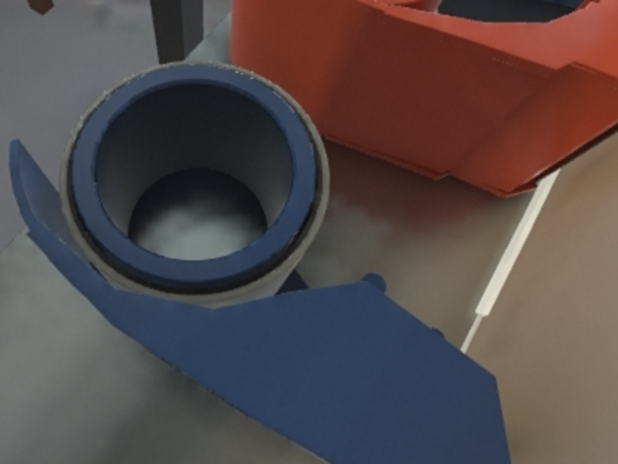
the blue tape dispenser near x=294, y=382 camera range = 10.7 centimetres
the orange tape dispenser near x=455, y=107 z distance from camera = 17.9 centimetres
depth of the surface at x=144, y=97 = 13.8 centimetres
